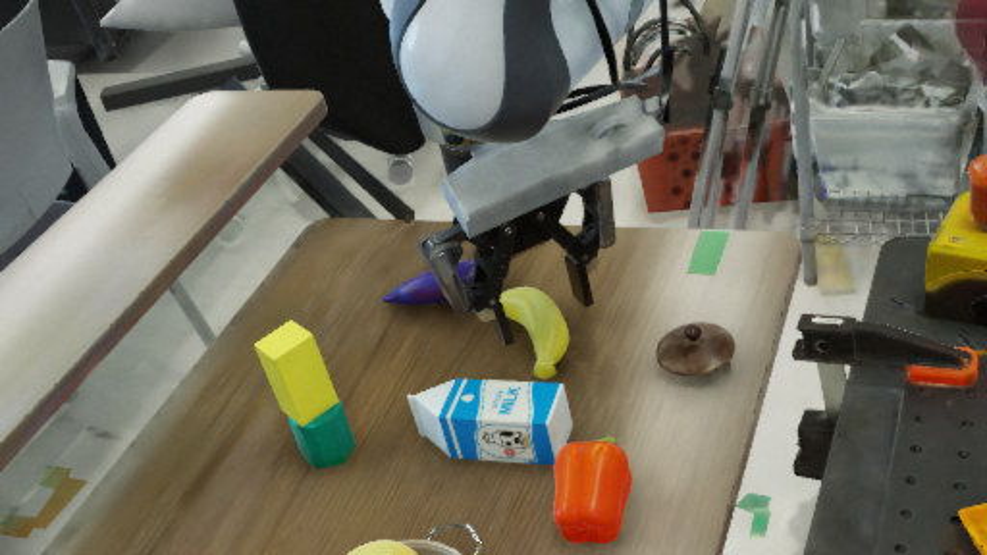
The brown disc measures 0.04 m across.
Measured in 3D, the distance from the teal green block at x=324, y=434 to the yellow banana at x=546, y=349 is 0.17 m.
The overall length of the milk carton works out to 0.11 m.
